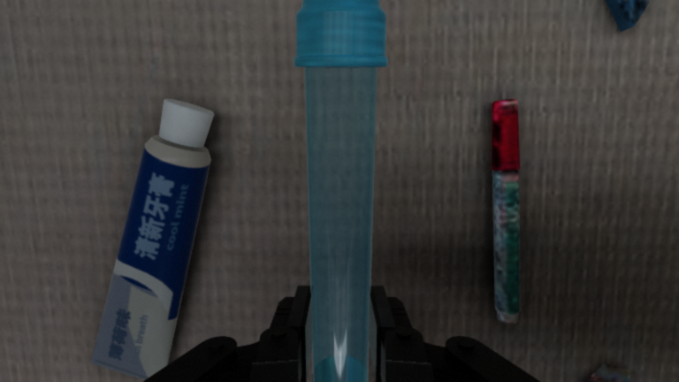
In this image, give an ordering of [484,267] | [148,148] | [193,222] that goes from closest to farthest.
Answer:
[148,148], [193,222], [484,267]

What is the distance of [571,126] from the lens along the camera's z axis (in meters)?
0.242

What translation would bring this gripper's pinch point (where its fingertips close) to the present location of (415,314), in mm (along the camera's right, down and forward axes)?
(53, 34, 103)

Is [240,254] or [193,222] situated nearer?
[193,222]

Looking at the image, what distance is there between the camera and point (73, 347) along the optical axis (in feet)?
0.885

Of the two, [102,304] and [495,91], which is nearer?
[495,91]

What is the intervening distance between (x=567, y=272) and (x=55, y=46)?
1.221ft

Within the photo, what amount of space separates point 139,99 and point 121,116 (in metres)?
0.017

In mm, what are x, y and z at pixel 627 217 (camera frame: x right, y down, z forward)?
(193, 17, 250)

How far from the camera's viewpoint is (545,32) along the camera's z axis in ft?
0.770

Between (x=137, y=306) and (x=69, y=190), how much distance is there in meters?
0.093

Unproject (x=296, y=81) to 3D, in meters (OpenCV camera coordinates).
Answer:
(-0.028, -0.071, 0.242)

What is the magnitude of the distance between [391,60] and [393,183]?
0.260ft

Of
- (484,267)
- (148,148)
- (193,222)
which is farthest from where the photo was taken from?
(484,267)

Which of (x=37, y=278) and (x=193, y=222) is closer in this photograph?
(x=193, y=222)

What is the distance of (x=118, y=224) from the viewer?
25.7cm

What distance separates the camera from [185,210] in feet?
0.744

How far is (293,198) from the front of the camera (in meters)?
0.252

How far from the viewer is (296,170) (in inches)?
9.82

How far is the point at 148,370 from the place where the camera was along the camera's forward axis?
0.260m

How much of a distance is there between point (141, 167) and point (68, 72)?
0.091 meters

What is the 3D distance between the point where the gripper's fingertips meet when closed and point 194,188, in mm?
124

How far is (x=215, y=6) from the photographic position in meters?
0.236

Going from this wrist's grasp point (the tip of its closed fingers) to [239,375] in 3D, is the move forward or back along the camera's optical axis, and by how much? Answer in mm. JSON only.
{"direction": "back", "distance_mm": 47}

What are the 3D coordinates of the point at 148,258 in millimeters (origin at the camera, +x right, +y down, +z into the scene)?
(-118, 42, 229)

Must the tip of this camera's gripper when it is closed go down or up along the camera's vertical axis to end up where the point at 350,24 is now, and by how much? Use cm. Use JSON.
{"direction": "up", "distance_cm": 10.2}

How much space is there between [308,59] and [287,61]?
13.3 centimetres
